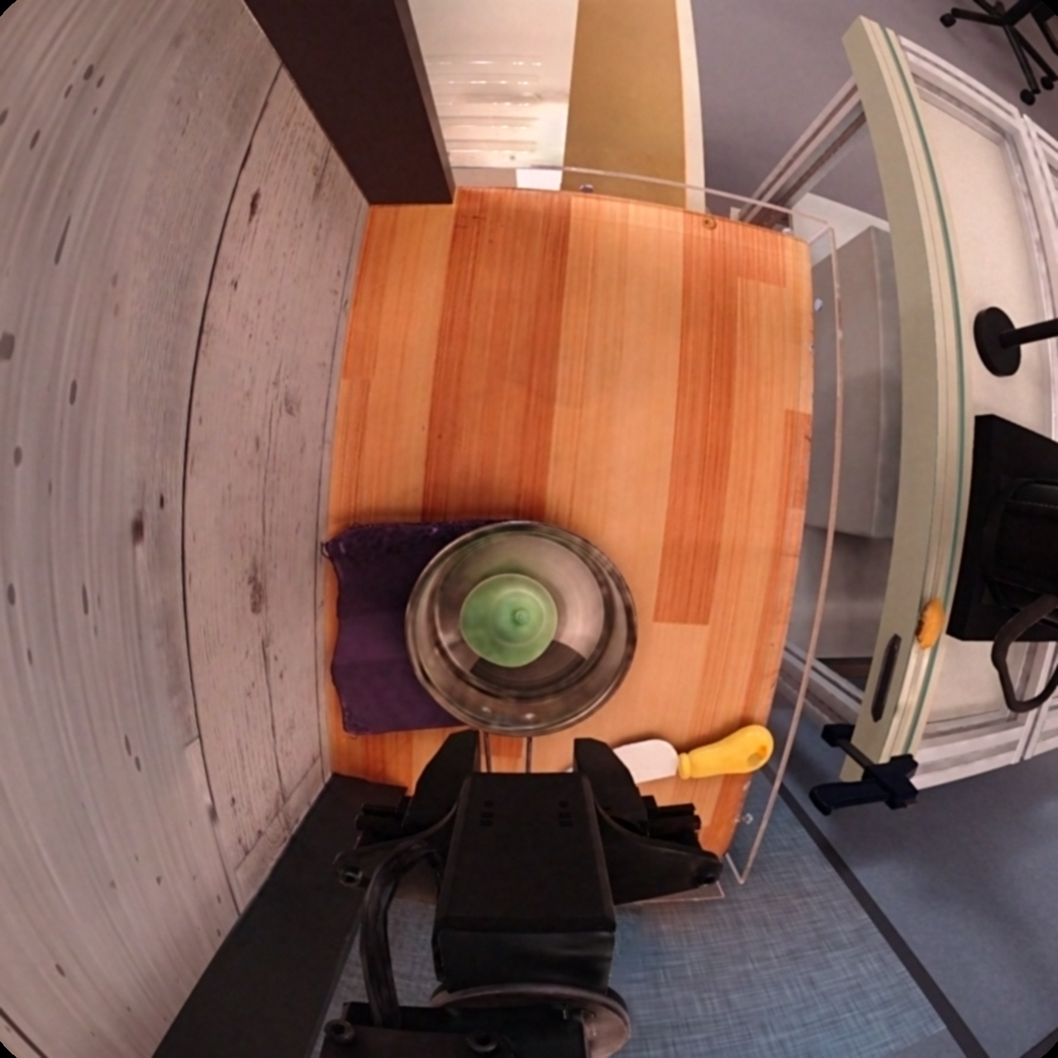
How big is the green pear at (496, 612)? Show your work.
Real size ≈ 4.0 cm
Edge pixels: (466, 597), (551, 640)
Size in the image = √((551 − 466)² + (640 − 597)²) = 95 px
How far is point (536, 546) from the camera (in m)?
0.230
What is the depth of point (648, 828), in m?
0.123
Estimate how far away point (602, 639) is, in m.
0.237
